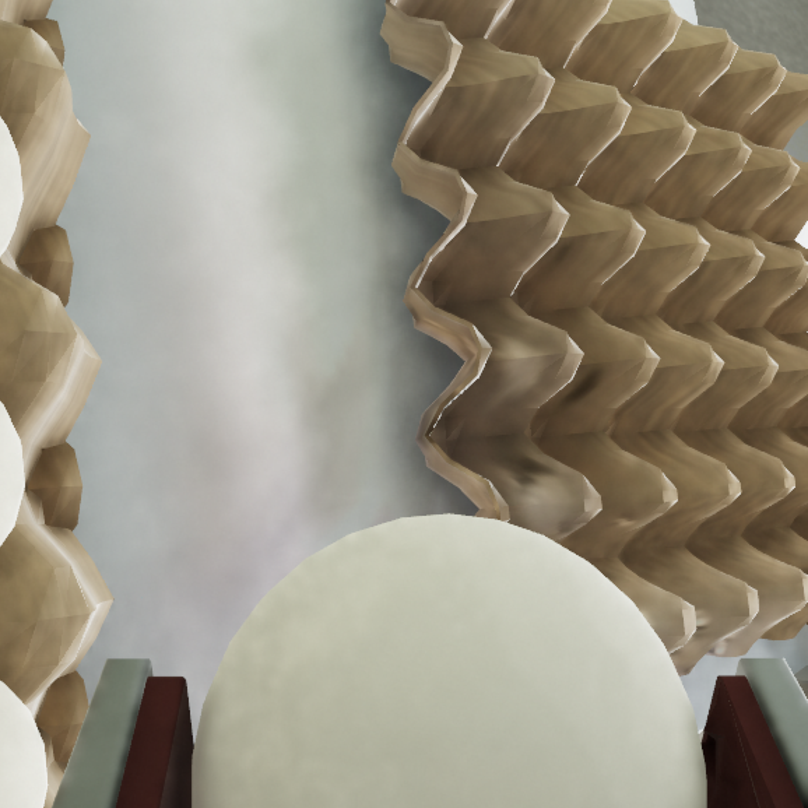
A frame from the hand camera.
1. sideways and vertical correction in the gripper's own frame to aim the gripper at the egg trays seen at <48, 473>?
Left: 7.4cm, down: 5.4cm
